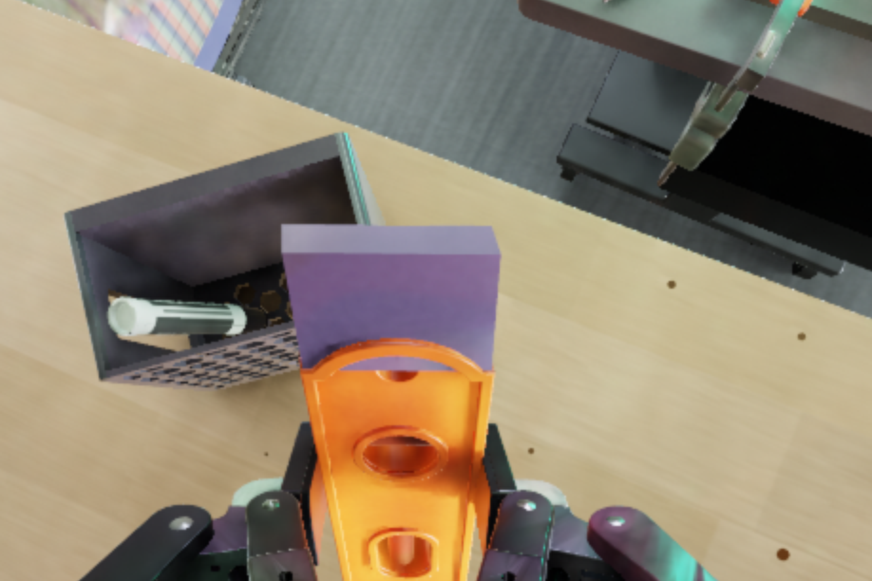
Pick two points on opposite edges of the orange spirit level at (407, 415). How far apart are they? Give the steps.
True span ≈ 4.2 cm
Endpoints: (310, 415), (489, 415)
Span in pixels = 489 - 310 = 179 px
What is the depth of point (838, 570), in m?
0.387
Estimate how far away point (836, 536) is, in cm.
38.8
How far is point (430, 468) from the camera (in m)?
0.173
